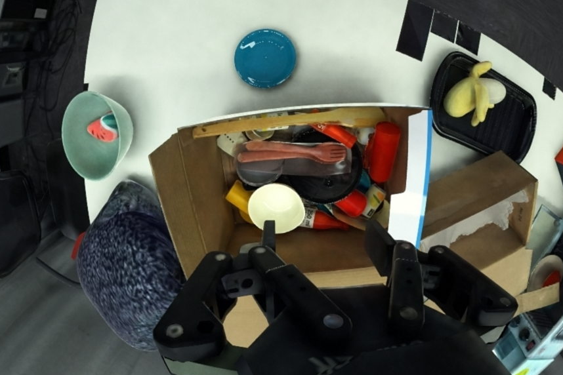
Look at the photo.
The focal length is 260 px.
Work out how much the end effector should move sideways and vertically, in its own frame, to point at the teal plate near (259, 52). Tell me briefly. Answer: It's 0.053 m left and 0.177 m up.
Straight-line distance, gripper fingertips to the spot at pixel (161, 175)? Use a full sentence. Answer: The straight-line distance between the gripper tips and the spot at pixel (161, 175) is 0.166 m.
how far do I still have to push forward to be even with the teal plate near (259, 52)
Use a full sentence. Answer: Projected onto the approach axis, the distance from the fingertips to the teal plate near (259, 52) comes to 0.281 m.
